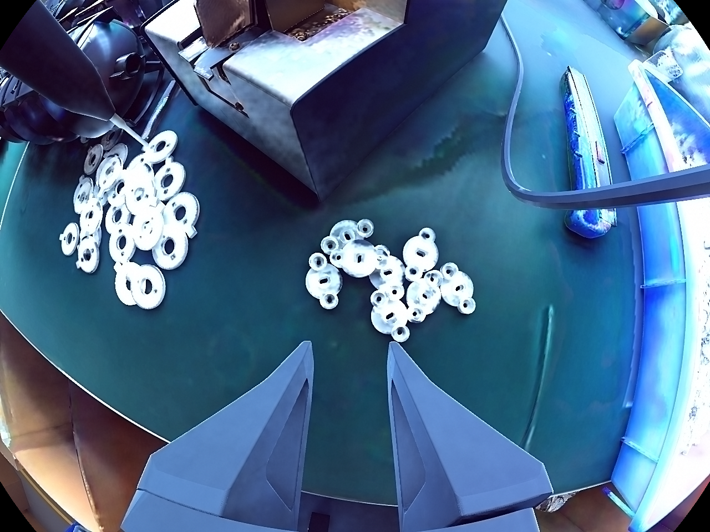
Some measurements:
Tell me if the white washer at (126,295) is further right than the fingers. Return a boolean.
false
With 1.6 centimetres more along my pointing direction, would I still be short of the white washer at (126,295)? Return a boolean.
true
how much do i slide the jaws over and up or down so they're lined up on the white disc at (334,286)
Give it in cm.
left by 0.9 centimetres, up by 0.7 centimetres
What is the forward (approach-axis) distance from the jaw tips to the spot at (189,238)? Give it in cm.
5.8 centimetres
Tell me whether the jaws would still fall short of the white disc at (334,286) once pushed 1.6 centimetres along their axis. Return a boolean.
true
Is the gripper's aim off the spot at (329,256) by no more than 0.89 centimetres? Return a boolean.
false
